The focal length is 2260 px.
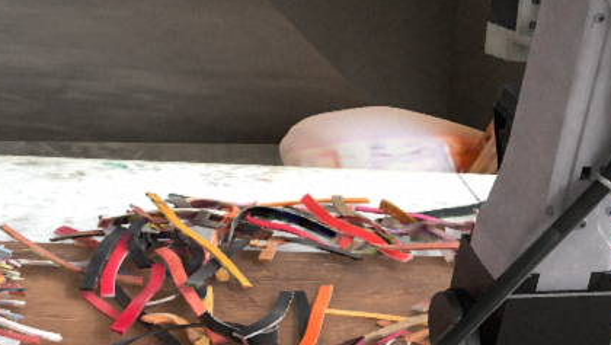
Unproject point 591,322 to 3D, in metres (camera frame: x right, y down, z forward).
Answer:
(0.146, 0.077, 1.157)

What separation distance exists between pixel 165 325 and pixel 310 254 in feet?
0.664

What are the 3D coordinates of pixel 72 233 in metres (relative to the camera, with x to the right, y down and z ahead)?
(-0.168, 0.044, 1.625)

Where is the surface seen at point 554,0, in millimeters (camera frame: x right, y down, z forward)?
(120, -83, 1094)

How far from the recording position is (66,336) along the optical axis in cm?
143.5

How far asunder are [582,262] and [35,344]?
15.47 inches

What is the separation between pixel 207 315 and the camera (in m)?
1.436

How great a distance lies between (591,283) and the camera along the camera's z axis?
3.770ft

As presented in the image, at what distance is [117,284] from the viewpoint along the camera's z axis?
1.527 metres

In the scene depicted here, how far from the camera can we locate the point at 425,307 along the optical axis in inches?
60.64

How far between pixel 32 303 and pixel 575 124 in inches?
20.15

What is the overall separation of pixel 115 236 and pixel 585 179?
21.58 inches

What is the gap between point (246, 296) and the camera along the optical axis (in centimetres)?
154.3

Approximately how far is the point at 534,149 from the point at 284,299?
44.1cm

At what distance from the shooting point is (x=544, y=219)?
112.2 centimetres

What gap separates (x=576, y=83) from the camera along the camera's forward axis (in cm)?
108.8

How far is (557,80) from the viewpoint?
43.16 inches
